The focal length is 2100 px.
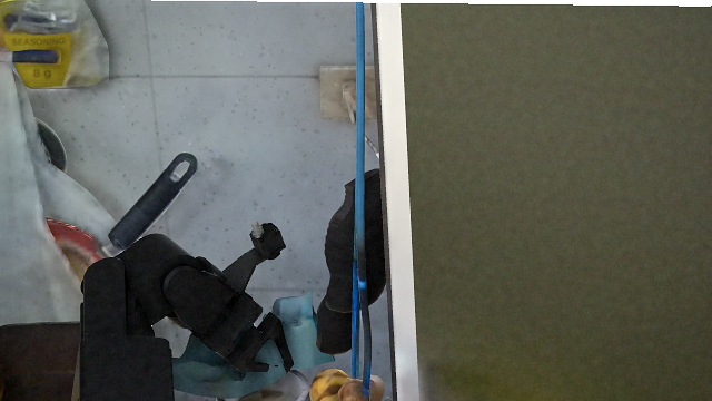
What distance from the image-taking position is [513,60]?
62.53 inches

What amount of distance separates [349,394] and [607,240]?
342 mm

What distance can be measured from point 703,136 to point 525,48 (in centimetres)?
15.4

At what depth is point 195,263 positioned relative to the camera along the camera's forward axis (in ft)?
6.898

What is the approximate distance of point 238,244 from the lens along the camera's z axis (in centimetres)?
265.2

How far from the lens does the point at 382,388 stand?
1.968 metres

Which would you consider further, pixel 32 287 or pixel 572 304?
pixel 32 287

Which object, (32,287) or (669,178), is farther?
(32,287)

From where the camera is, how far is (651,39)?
157.0 cm

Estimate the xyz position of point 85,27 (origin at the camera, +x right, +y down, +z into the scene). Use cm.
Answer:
(-31.9, -20.4, 247.8)

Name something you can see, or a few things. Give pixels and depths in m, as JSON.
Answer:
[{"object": "kitchen utensil", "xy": [140, 219], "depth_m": 2.507}]

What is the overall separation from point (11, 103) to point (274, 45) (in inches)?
12.57

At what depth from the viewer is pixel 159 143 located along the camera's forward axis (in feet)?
8.510

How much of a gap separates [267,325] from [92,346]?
267mm

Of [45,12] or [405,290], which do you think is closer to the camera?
[405,290]

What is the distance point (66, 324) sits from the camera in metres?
2.463

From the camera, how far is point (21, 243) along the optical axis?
99.87 inches

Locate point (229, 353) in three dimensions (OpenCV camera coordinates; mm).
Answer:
(-129, 156, 2140)
